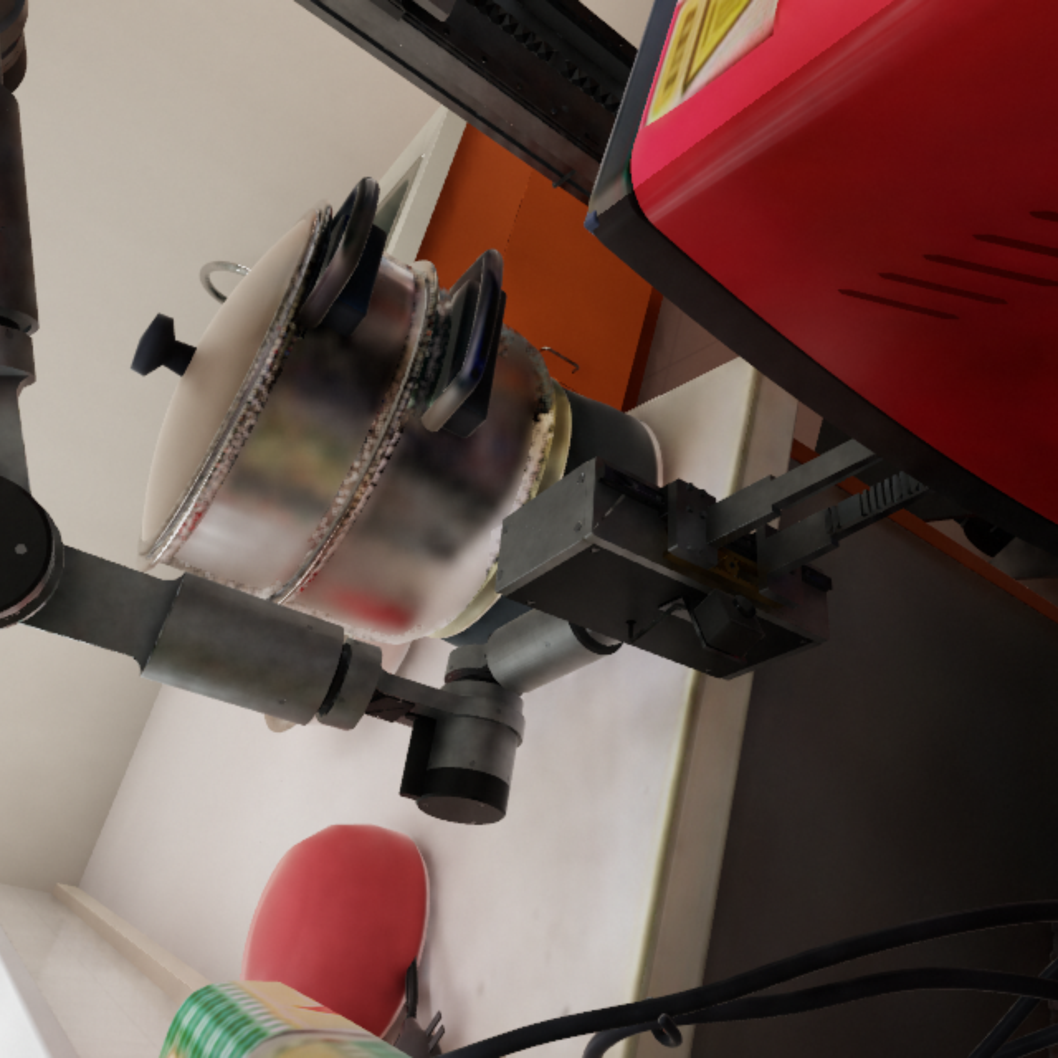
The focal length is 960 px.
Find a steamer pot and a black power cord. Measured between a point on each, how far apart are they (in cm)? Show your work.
Steamer pot: pixel (433, 447), depth ~ 63.1 cm
Black power cord: pixel (708, 1002), depth ~ 39.6 cm
Gap in the image plane ~ 29.7 cm
Depth gap = 63.1 - 39.6 = 23.5 cm
Straight-line distance = sqrt(gap in the image plane**2 + depth gap**2) = sqrt(29.7**2 + 23.5**2) = 37.9 cm
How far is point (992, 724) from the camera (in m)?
0.871
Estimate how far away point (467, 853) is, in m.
0.767
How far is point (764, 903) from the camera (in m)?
0.672
